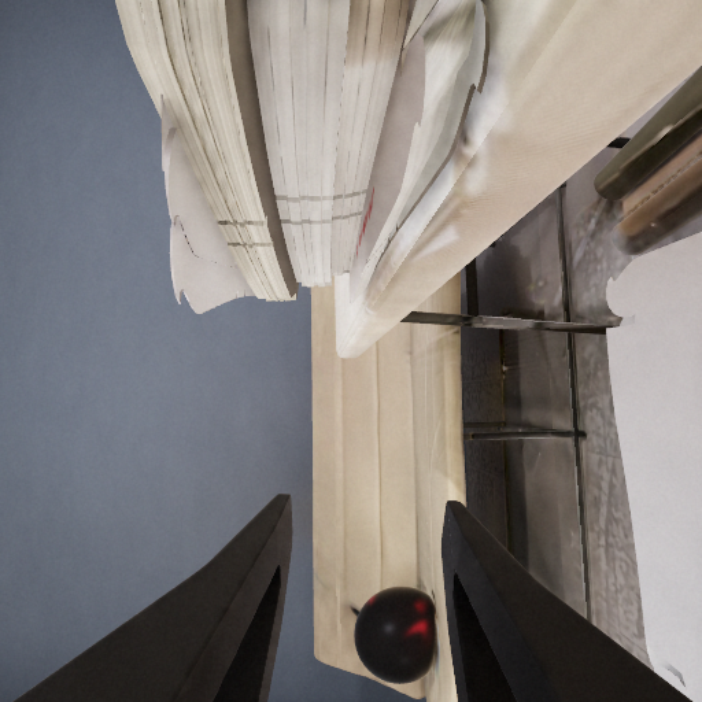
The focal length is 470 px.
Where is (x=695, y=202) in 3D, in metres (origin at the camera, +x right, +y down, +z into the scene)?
(0.651, -0.281, 0.897)

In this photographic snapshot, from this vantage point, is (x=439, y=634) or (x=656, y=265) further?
(x=439, y=634)

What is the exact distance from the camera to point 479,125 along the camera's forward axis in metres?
0.158

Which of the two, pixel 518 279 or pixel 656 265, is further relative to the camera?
pixel 518 279

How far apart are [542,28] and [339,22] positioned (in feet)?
0.234

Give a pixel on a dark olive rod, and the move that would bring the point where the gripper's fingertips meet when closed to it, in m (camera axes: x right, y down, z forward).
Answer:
(679, 124), offset (0.638, -0.481, 0.820)

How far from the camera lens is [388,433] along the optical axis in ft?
6.133

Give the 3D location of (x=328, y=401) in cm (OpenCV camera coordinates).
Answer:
(-9.7, 21.5, 204.5)

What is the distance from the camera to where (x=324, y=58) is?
169 mm

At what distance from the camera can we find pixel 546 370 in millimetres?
1623

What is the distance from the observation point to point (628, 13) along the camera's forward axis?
0.338ft

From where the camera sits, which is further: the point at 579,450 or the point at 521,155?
the point at 579,450

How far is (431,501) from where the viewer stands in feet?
5.009

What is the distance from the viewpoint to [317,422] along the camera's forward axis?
2.074m

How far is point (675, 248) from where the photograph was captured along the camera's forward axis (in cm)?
32.3

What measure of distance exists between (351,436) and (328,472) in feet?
0.636

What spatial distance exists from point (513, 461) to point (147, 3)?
1.994 meters

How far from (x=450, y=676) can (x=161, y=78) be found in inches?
62.08
